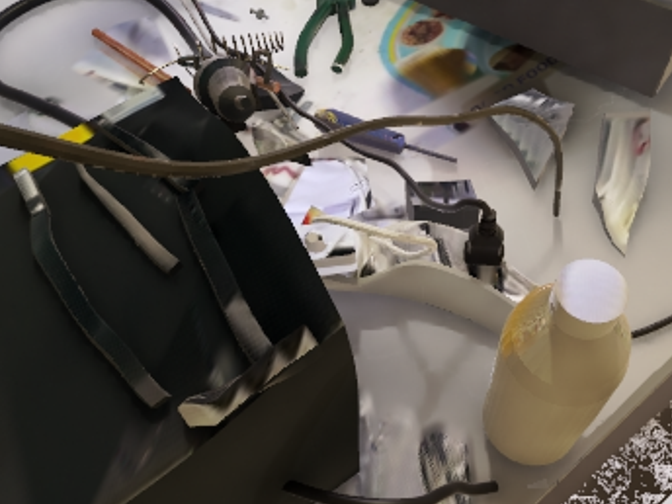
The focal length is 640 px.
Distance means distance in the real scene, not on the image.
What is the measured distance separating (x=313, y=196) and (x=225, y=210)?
194mm

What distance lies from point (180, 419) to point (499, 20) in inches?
18.10

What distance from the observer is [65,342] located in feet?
1.016

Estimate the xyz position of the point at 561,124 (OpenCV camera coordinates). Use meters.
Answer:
(0.188, -0.106, 0.515)

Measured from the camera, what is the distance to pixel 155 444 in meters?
0.278

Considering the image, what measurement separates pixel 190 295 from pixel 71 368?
0.061 m

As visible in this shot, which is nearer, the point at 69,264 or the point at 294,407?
the point at 294,407

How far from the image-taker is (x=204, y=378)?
28.8cm

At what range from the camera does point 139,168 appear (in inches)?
7.14

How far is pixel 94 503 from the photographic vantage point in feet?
0.888

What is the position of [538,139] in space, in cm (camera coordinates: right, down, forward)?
(16.5, -9.2, 50.9)

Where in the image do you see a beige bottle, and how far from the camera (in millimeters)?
(567,370), 266 millimeters

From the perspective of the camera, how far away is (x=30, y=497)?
0.277 meters

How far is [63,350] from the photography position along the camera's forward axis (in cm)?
30.8

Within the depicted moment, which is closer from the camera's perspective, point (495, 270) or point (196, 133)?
point (196, 133)

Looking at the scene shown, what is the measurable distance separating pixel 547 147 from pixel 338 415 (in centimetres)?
28.8

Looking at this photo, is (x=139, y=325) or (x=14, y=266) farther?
(x=14, y=266)

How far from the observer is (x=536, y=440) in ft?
1.103
